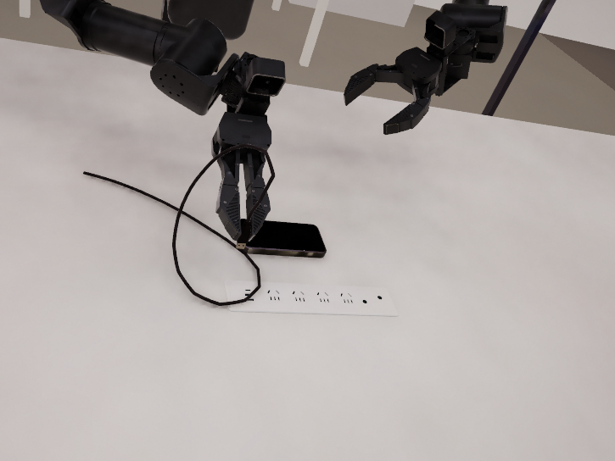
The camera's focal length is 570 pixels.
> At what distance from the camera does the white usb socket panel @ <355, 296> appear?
94.5 cm
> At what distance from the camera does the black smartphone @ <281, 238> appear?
98.5 cm
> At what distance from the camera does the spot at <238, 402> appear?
72.6 cm
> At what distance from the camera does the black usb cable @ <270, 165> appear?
75.8 cm
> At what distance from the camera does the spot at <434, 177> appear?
135.6 cm
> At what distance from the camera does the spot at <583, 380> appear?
96.3 cm
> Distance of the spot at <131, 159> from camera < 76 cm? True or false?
false
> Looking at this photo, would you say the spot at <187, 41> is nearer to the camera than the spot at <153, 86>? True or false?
true
